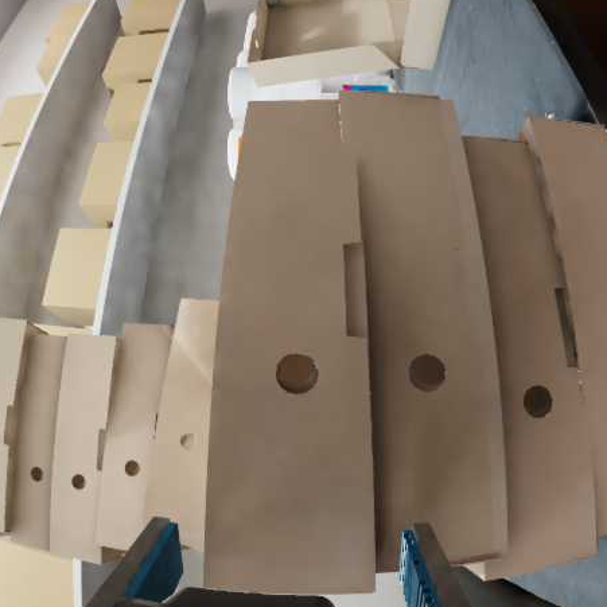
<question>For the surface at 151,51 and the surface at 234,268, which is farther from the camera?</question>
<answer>The surface at 151,51.</answer>
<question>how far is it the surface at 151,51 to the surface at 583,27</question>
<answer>137.1 cm.</answer>
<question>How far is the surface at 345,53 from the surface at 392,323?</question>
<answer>60.3 cm.</answer>
